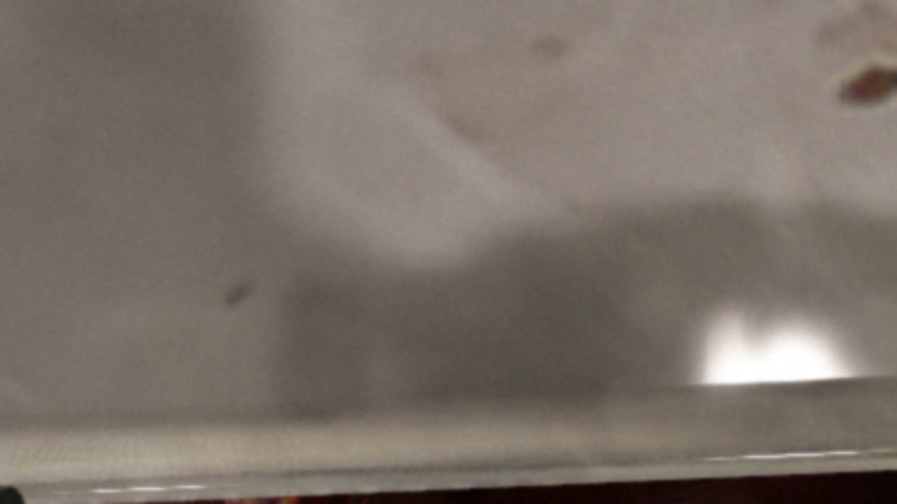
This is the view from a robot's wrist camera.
Question: How much space is there between your fingertips and the surface at (871,464)?
Answer: 0.065 m.

Question: Is the surface at (791,442) inside 0.026 m of the manipulator's finger tips?
Answer: No.

